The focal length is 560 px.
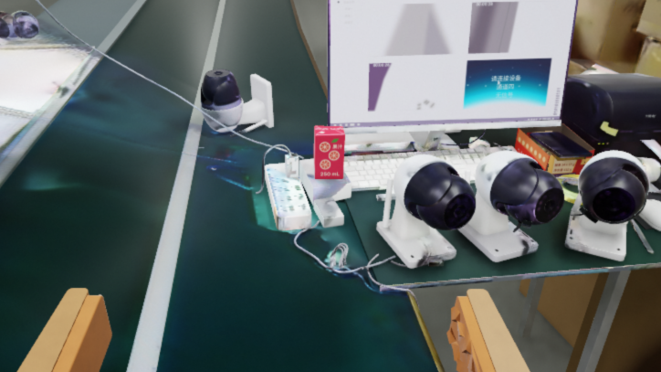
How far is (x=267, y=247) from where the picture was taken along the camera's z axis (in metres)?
1.123

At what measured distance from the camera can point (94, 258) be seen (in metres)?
1.079

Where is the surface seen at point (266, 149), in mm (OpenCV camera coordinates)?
(-173, -98, 1500)

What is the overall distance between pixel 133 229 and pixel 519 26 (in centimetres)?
94.4

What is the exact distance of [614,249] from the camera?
1.103 m

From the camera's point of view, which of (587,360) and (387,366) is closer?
(387,366)

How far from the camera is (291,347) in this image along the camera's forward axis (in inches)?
35.23

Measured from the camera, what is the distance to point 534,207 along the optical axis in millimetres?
982

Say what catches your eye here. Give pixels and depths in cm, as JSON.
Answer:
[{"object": "computer monitor", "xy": [514, 39], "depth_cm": 127.6}, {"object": "white power strip", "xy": [281, 196], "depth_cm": 122.0}, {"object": "red drink carton", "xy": [330, 139], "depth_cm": 121.9}]

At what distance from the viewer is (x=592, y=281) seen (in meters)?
1.822

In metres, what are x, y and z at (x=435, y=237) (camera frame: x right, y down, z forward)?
(0.205, 0.100, 1.121)

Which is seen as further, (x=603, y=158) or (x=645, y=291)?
(x=645, y=291)

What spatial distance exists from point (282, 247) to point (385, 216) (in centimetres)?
21.4

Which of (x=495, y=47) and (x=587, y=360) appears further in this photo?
(x=587, y=360)

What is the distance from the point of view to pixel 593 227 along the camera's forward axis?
115.5 centimetres

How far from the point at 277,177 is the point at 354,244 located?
267 millimetres

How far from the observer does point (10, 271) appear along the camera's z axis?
103.7cm

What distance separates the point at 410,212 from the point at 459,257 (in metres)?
0.154
